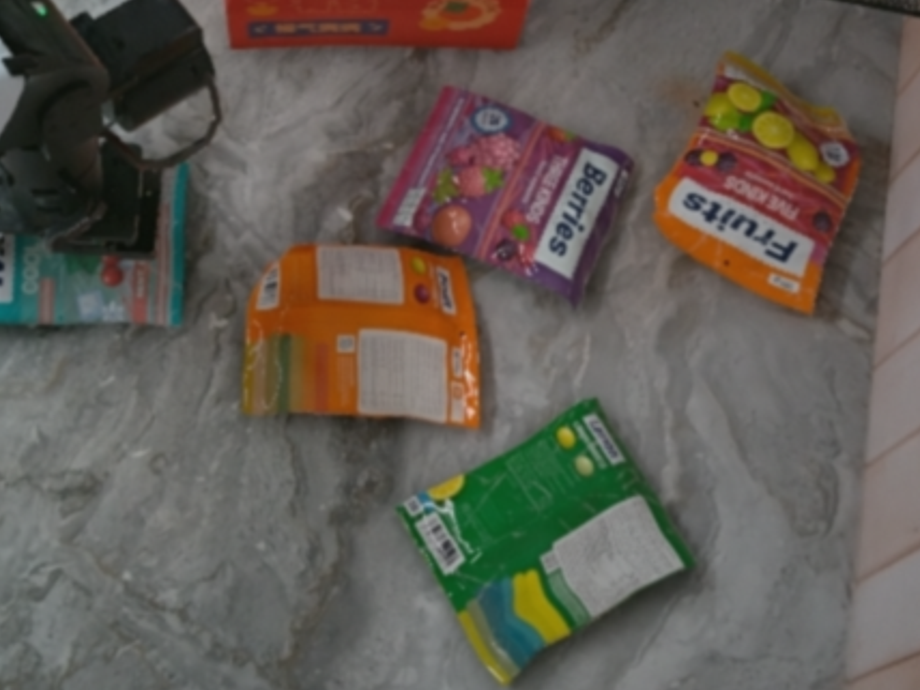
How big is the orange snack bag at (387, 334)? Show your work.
True span ~ 15.2 cm
Endpoints: (247, 325), (476, 340)
Span in the image = sqrt((476 - 247)**2 + (340 - 325)**2) = 229 px
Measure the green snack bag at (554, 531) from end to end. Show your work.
True span ~ 14.8 cm
Endpoints: (448, 597), (644, 476)
Span in the image = sqrt((644 - 448)**2 + (597 - 476)**2) = 230 px
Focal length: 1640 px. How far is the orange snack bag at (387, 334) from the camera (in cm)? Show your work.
Distance from the camera = focal length * true span / span in the image = 1640 * 15.2 / 229 = 108.9 cm
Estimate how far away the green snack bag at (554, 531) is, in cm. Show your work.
Distance from the camera = focal length * true span / span in the image = 1640 * 14.8 / 230 = 105.5 cm
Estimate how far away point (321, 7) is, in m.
1.124
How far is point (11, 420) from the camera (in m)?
1.063
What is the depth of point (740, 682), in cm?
101.4
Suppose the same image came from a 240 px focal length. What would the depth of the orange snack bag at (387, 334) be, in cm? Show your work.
Distance from the camera = focal length * true span / span in the image = 240 * 15.2 / 229 = 15.9 cm
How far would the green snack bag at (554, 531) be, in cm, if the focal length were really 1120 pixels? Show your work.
Distance from the camera = focal length * true span / span in the image = 1120 * 14.8 / 230 = 72.1 cm
